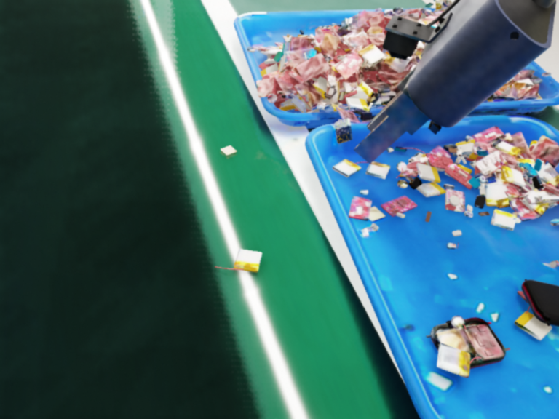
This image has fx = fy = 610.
Between the open gadget case at column 456, row 351 and the battery at column 380, row 169, the object deeper in the scene is the battery.
The distance between the lens and the spot at column 228, row 132 is 61 centimeters.
Looking at the spot at column 359, row 265 and the spot at column 266, row 67, what sits nearer the lens is the spot at column 359, row 265.
The real-world distance between the open gadget case at column 456, row 351 and the battery at column 380, row 169 is approximately 21 centimeters.
The depth at the spot at column 100, row 285 is 44 centimeters.
Measured from the camera, the closer of the spot at column 536, row 370 and the spot at column 381, row 235 is the spot at column 536, row 370.
The range from the camera to the spot at column 141, row 8 is 83 centimeters.
